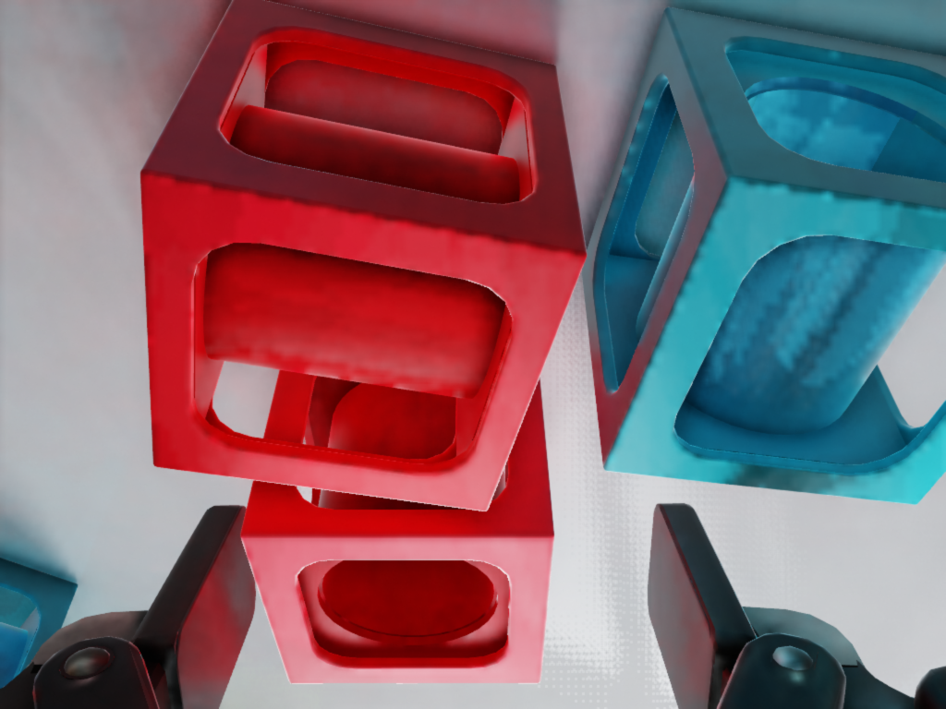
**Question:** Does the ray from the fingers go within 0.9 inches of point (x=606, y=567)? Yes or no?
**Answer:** No.

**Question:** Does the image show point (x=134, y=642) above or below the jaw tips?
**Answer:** Below.

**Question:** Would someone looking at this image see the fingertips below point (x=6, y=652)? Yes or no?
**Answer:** No.

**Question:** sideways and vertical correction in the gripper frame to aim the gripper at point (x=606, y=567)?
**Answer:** 1.4 inches right and 1.5 inches down.

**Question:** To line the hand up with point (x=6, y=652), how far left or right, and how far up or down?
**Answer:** 4.1 inches left and 2.0 inches down.

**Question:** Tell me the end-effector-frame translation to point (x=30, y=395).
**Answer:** 3.2 inches left, 0.7 inches up and 0.8 inches forward.

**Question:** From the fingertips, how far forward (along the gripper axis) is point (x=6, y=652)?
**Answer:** 1.2 inches.

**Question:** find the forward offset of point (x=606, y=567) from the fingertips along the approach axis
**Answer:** 1.8 inches.

